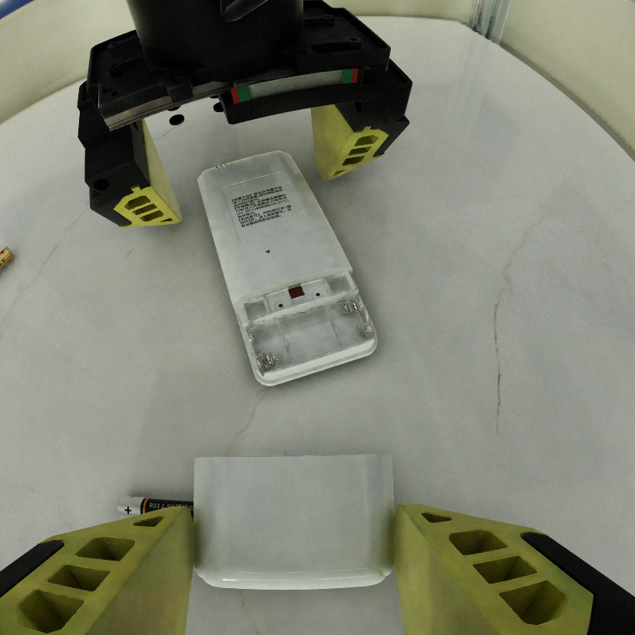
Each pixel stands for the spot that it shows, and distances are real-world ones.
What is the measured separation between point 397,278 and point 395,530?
0.121 metres

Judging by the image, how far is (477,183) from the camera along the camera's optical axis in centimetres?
21.8

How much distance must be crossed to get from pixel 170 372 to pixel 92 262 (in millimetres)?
91

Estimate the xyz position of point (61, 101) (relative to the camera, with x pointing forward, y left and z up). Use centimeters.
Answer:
(30.5, 27.5, 26.2)

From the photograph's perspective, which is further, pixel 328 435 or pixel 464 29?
pixel 464 29

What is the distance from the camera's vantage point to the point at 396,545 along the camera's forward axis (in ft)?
0.270

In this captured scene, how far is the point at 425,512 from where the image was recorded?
0.078m

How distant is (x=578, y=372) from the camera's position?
158mm

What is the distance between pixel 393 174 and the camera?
216mm

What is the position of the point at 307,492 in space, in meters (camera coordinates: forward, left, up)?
(0.085, 0.002, -0.043)

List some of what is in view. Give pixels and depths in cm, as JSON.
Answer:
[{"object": "white remote control", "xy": [315, 286], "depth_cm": 15.8}]

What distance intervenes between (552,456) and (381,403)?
8.6cm

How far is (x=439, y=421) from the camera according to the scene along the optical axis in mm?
146

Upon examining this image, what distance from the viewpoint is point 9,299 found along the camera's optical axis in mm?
176

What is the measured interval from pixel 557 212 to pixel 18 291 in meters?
0.350

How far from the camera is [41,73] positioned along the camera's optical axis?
0.300 metres

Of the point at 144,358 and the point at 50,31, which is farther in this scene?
the point at 50,31

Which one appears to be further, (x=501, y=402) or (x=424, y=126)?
(x=424, y=126)
